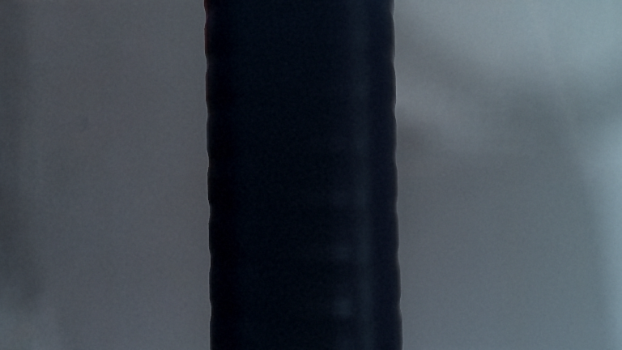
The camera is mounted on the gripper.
Q1. need distance point (342, 192) to point (487, 48)
[millimeters]
A1. about 111 mm

Q2. Point (297, 29) or point (487, 48): which one is nearer the camera?
A2. point (297, 29)

Q3. From the camera's viewpoint, is point (132, 79) closer in than point (342, 192)?
A3. no

Q4. Tell me the distance between point (297, 29) and point (10, 283). [millimeters]
A4. about 146 mm

Q5. how much deeper in the frame is point (10, 283) than point (295, 237)
[millimeters]
A5. about 106 mm

